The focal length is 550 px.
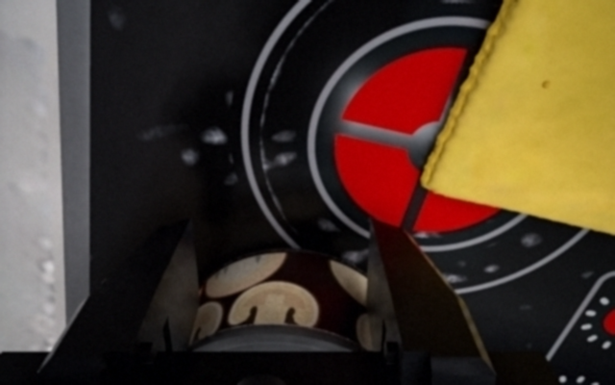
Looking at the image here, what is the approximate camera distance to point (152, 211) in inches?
5.84

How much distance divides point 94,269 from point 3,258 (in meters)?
0.03

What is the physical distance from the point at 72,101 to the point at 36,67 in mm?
11

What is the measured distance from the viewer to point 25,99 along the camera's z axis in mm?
134

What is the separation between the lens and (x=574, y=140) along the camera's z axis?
12.4 cm

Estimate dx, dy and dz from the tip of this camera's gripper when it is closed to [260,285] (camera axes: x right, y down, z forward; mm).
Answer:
(-5, 6, 1)

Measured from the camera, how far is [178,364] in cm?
9.8

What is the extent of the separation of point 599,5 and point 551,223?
0.189 feet

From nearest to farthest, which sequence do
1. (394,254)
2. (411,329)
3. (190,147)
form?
(411,329) < (394,254) < (190,147)

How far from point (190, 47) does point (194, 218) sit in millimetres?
47

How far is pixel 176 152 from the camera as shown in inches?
5.44

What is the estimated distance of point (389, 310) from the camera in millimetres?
102

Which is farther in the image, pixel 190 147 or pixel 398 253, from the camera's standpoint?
pixel 190 147

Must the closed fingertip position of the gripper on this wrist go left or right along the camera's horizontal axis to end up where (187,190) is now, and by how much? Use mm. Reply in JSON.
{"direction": "left", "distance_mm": 25}

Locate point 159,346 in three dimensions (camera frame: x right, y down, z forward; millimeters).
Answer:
(-28, 29, 104)

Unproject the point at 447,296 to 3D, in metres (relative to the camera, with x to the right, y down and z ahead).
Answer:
(0.026, 0.019, 0.101)

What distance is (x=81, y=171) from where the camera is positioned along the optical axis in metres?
0.14

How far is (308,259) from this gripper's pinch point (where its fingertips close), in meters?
0.01

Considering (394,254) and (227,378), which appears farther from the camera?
(394,254)

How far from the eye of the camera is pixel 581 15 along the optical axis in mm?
109

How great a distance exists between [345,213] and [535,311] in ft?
0.21

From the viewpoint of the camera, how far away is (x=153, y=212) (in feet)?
0.49

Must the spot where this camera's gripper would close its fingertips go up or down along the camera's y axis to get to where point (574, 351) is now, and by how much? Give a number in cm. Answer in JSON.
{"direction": "down", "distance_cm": 3.1}

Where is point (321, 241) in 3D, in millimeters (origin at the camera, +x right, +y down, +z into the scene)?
(4, 13, 150)

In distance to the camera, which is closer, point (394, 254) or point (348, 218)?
point (394, 254)

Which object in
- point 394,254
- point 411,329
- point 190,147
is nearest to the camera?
point 411,329

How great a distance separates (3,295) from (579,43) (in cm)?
17.3
